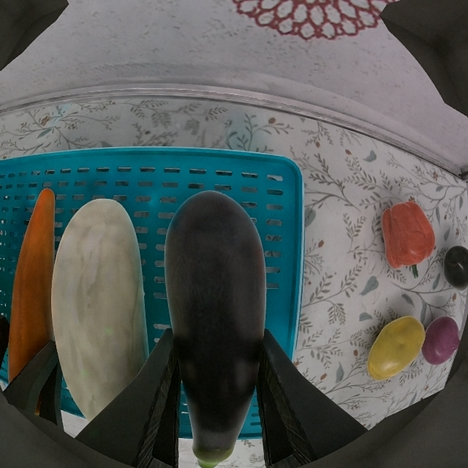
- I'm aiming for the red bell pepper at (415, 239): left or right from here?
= right
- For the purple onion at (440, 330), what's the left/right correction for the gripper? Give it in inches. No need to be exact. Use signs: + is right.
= 12
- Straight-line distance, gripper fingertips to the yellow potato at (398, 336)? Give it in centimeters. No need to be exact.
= 23
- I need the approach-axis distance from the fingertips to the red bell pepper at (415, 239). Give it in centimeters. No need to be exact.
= 9
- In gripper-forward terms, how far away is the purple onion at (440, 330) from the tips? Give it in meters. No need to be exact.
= 0.04
